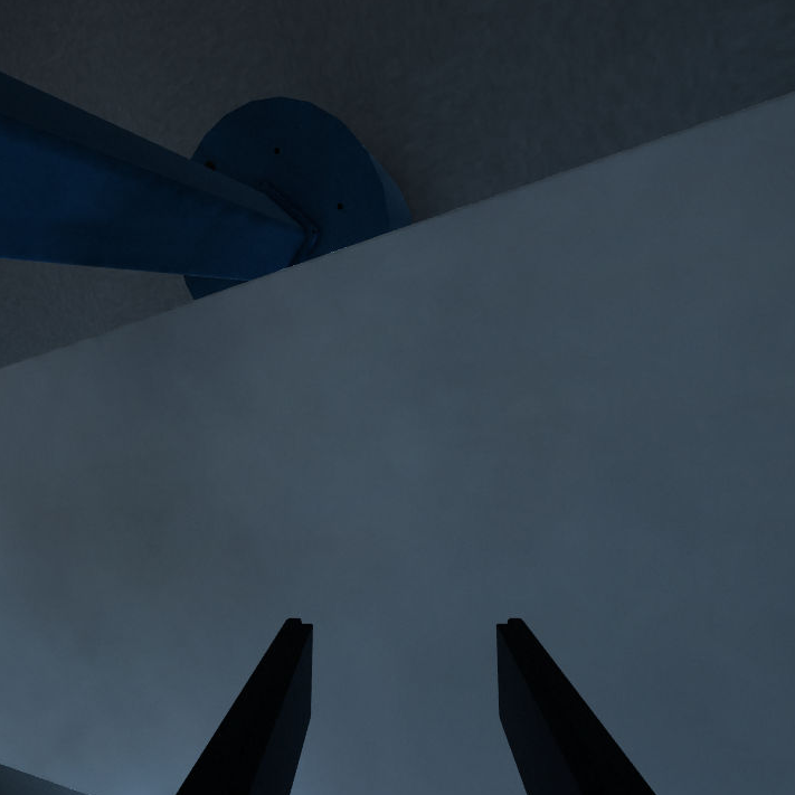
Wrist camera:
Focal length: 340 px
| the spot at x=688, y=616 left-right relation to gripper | right |
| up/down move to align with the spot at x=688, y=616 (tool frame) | down 0.071 m |
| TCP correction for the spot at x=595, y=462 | right 0.134 m, up 0.034 m |
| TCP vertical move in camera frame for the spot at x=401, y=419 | up |
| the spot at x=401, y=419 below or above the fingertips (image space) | above |
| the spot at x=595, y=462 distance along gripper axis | 0.140 m |
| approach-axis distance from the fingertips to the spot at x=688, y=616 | 0.154 m |
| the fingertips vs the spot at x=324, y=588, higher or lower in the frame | lower |
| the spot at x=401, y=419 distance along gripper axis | 0.173 m |
